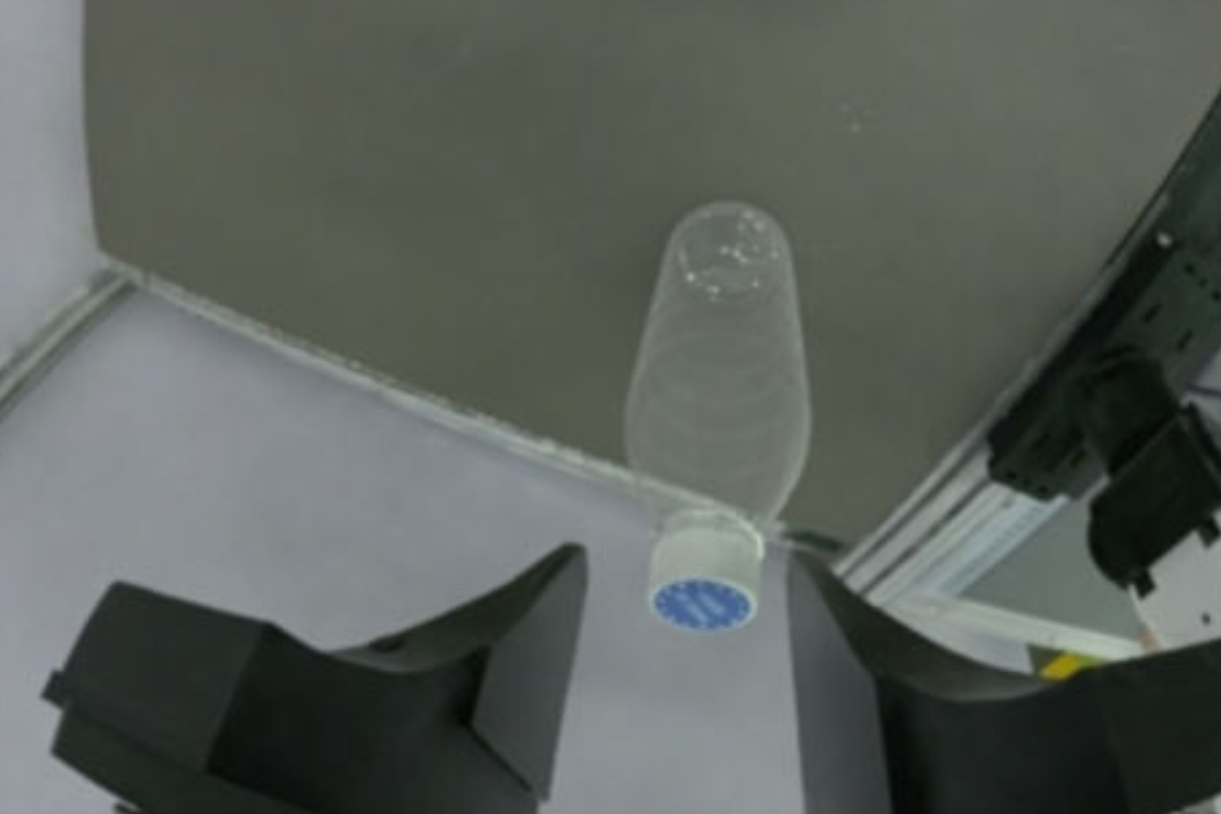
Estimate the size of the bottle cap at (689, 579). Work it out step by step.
Actual size ≈ 2.8 cm
Edge pixels: (649, 579), (756, 579)
Size in the image = 756 - 649 = 107 px
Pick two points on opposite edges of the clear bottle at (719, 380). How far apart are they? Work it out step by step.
Actual size ≈ 5.9 cm
Edge pixels: (631, 380), (805, 380)
Size in the image = 805 - 631 = 174 px
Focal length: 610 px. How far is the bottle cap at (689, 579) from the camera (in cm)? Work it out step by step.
Distance from the camera = focal length × actual size / size in the image = 610 × 2.8 / 107 = 16.0 cm
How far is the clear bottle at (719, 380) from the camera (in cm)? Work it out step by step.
Distance from the camera = focal length × actual size / size in the image = 610 × 5.9 / 174 = 20.7 cm
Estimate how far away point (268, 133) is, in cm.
29.7
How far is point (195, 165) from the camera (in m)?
0.311
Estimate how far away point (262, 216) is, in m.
0.334
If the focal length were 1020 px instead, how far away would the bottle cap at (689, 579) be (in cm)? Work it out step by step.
Distance from the camera = focal length × actual size / size in the image = 1020 × 2.8 / 107 = 26.7 cm
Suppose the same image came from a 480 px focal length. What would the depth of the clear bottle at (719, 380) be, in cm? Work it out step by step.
Distance from the camera = focal length × actual size / size in the image = 480 × 5.9 / 174 = 16.3 cm
